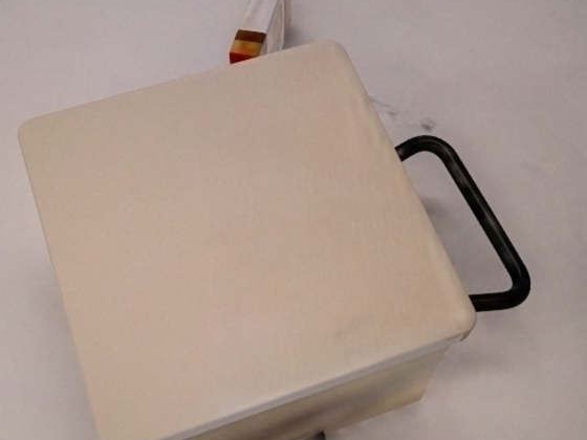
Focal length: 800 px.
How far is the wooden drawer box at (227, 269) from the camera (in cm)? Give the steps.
Actual size ≈ 14.8 cm
Edges: (64, 314), (428, 215)
Size in pixels = √((428 - 64)² + (314 - 215)²) = 377 px
Depth = focal length × actual size / size in pixels = 800 × 14.8 / 377 = 31.4 cm
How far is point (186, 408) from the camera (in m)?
0.284
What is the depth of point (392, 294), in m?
0.303
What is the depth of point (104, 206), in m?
0.323
